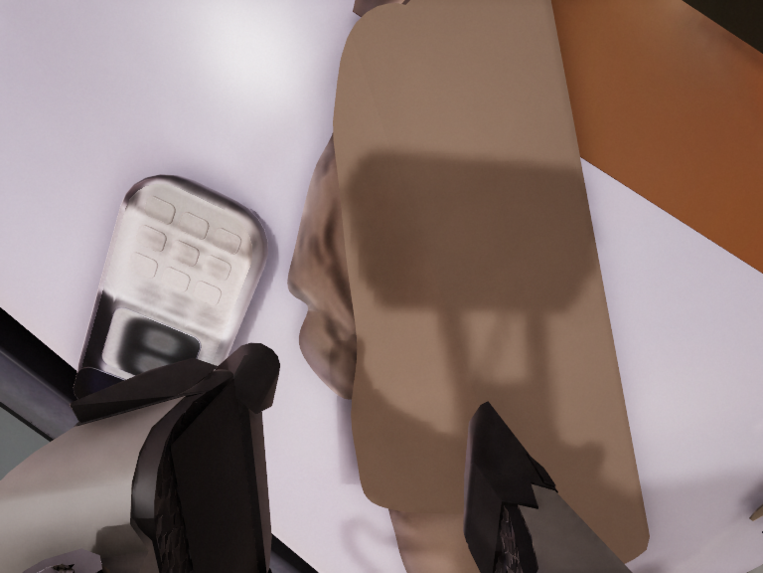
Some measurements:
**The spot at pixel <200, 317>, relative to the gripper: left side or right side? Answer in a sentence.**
In the photo, the spot at pixel <200, 317> is found to the left of the gripper.

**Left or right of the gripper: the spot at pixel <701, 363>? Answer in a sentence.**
In the photo, the spot at pixel <701, 363> is found to the right of the gripper.

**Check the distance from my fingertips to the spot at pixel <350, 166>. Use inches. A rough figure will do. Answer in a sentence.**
The Euclidean distance from the gripper fingertips to the spot at pixel <350, 166> is 3 inches.

